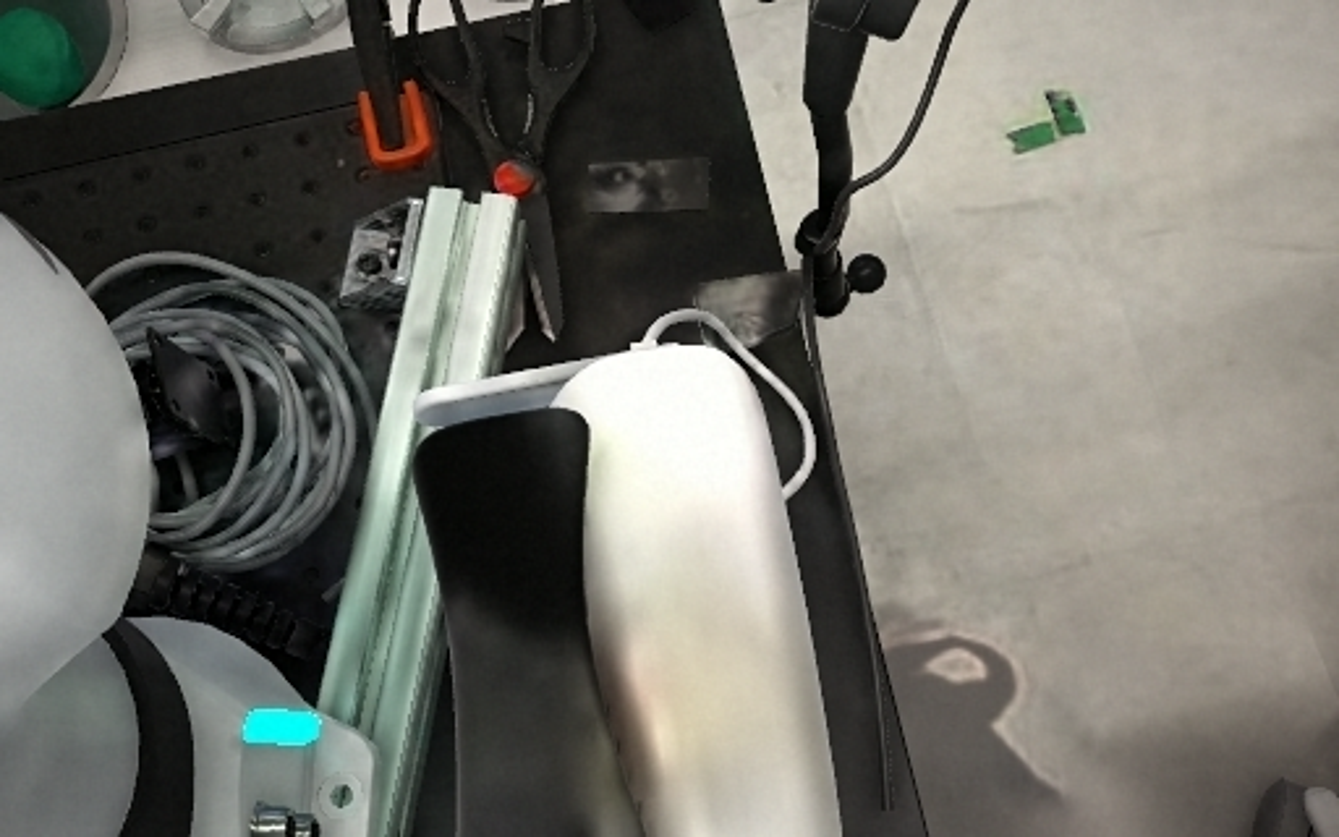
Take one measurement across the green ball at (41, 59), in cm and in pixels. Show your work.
True size ≈ 6.3 cm
Edges: (41, 13), (41, 107)
Size in the image = 107 - 13 = 94 px
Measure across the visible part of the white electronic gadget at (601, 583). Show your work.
True size ≈ 11.4 cm
Edges: (439, 594), (799, 570)
Size in the image = √((799 - 439)² + (594 - 570)²) = 361 px
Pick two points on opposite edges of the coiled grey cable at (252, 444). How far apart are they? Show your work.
True size ≈ 13.5 cm
Edges: (208, 256), (279, 556)
Size in the image = √((279 - 208)² + (556 - 256)²) = 308 px
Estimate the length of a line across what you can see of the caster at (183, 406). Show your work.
True size ≈ 4.9 cm
Edges: (169, 340), (192, 449)
Size in the image = √((192 - 169)² + (449 - 340)²) = 111 px
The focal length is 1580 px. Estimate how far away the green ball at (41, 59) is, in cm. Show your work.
Distance = focal length · true size / size in the image = 1580 · 6.3 / 94 = 105.9 cm
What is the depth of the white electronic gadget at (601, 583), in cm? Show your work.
Distance = focal length · true size / size in the image = 1580 · 11.4 / 361 = 49.9 cm
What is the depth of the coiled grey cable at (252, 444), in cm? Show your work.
Distance = focal length · true size / size in the image = 1580 · 13.5 / 308 = 69.3 cm
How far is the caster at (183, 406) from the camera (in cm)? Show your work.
Distance = focal length · true size / size in the image = 1580 · 4.9 / 111 = 69.7 cm
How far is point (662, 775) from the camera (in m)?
0.465
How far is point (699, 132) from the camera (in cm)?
72.5
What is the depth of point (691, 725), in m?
0.468
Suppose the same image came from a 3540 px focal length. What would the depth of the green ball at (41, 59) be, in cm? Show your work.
Distance = focal length · true size / size in the image = 3540 · 6.3 / 94 = 237.3 cm
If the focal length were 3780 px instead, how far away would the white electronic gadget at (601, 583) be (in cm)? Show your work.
Distance = focal length · true size / size in the image = 3780 · 11.4 / 361 = 119.4 cm
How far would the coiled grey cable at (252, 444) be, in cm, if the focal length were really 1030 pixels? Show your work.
Distance = focal length · true size / size in the image = 1030 · 13.5 / 308 = 45.1 cm
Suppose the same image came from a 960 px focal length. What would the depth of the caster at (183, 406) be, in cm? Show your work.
Distance = focal length · true size / size in the image = 960 · 4.9 / 111 = 42.4 cm
